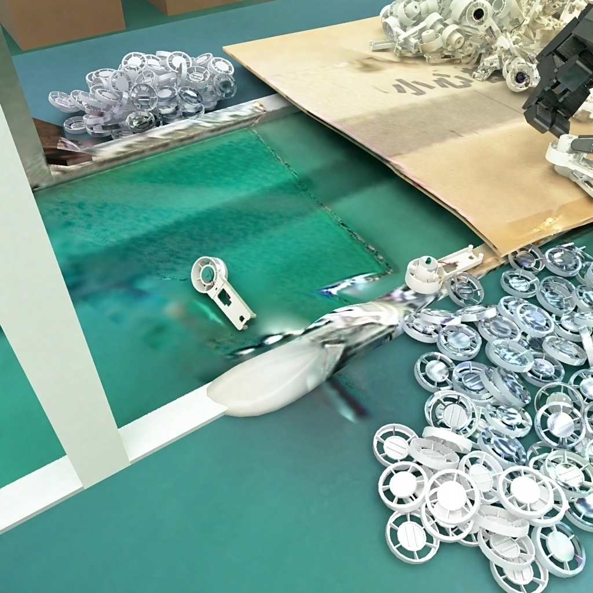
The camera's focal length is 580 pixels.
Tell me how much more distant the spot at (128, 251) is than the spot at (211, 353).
approx. 100mm
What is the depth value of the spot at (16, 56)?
approx. 1023mm
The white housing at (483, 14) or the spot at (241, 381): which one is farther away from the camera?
the white housing at (483, 14)
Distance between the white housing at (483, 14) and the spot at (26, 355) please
approx. 904mm
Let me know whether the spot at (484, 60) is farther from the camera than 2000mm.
no
